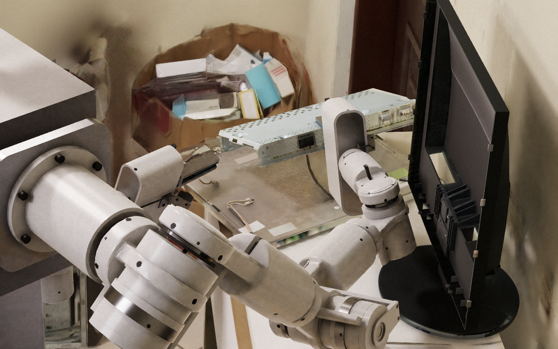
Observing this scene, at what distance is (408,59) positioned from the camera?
3438 mm

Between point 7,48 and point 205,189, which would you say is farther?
point 205,189

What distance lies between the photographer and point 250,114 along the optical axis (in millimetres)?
3655

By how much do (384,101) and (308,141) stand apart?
0.608ft

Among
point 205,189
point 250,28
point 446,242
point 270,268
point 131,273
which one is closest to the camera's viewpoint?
point 131,273

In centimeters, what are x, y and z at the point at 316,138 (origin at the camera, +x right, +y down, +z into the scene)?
(6.0, -5.7, 224.4)

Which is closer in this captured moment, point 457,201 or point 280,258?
point 280,258

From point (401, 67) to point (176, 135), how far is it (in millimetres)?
622

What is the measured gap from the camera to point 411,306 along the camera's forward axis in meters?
2.038

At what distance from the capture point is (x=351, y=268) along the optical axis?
1.852 meters

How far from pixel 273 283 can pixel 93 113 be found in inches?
11.67

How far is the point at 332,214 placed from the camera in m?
2.234

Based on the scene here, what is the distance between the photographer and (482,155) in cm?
195.4

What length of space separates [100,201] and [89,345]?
7.074ft

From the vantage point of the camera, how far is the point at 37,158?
1.572 meters

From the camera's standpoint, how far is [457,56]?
6.648 ft

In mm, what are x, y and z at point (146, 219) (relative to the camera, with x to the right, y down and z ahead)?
(-142, 48, 1525)
